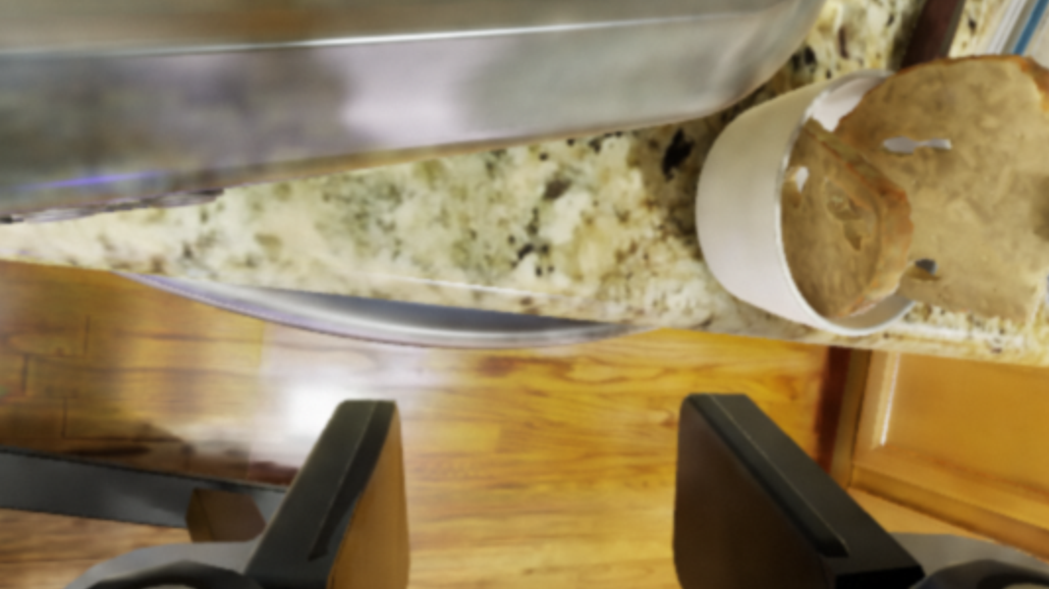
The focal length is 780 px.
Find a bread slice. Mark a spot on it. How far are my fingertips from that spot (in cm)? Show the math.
Where the fingertips would meet: at (539, 484), depth ≈ 8.6 cm
Bread slice: at (993, 228), depth ≈ 29.3 cm
Ahead = object depth - fingertip depth = 29.3 - 8.6 = 20.7 cm
Right of the fingertips ≈ 18.4 cm
Down from the fingertips ≈ -5.4 cm
Straight-line distance = √(ahead² + right² + down²) = √(20.7² + 18.4² + (-5.4)²) = 28.2 cm
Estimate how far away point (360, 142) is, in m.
0.087
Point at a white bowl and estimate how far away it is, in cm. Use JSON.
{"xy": [737, 258], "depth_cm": 31.9}
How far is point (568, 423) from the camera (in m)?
1.442
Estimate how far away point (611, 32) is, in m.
0.090
